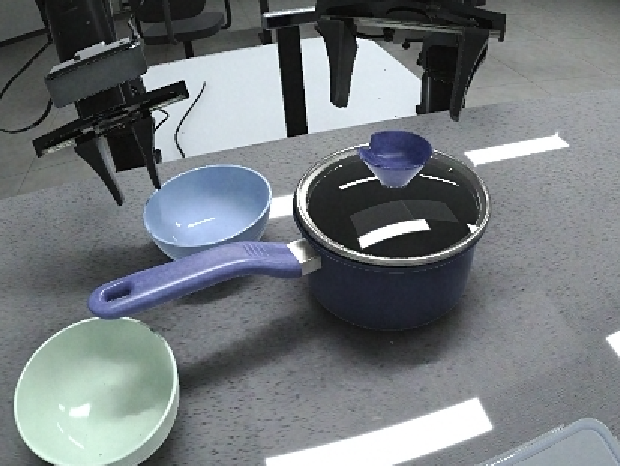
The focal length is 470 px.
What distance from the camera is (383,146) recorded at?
380 mm

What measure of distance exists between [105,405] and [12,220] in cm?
35.4

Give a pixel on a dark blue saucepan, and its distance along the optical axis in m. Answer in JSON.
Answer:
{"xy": [418, 289], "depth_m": 0.352}

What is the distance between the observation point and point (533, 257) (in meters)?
0.44

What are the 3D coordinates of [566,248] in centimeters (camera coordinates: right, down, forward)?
(27.2, 2.0, 44.4)

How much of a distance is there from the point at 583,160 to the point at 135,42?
0.57m

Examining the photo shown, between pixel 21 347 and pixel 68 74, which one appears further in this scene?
pixel 21 347

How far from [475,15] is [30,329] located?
1.627ft

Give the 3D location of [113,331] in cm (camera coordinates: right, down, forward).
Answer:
(-16.0, 8.2, 35.2)

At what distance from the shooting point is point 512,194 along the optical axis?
1.704 ft

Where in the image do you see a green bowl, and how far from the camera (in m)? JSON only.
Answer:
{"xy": [86, 427], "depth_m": 0.324}

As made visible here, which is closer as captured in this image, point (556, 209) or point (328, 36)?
point (328, 36)

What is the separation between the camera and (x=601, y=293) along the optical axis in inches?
15.47

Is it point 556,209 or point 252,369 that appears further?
point 556,209

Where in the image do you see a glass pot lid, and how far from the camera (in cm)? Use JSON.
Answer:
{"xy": [353, 217], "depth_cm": 35.5}

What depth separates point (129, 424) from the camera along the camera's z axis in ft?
1.08

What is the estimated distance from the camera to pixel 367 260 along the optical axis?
1.087 ft

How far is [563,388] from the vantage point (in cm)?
32.6

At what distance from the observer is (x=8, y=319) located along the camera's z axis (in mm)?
417

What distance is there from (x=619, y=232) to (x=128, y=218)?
1.899 ft
